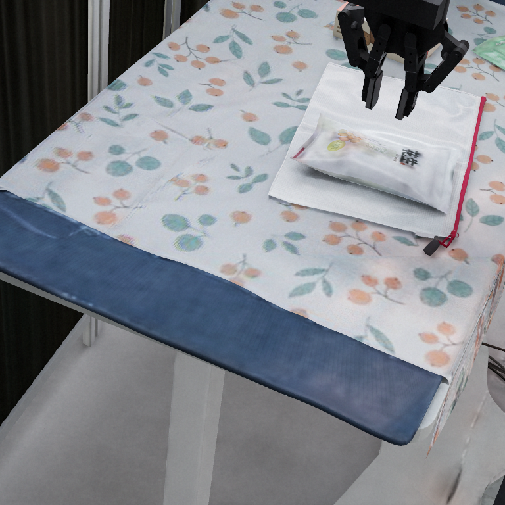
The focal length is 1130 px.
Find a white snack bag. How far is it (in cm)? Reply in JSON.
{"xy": [434, 166], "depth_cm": 148.2}
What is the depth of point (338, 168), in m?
1.452
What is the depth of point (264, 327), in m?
1.260
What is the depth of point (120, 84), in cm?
157.4
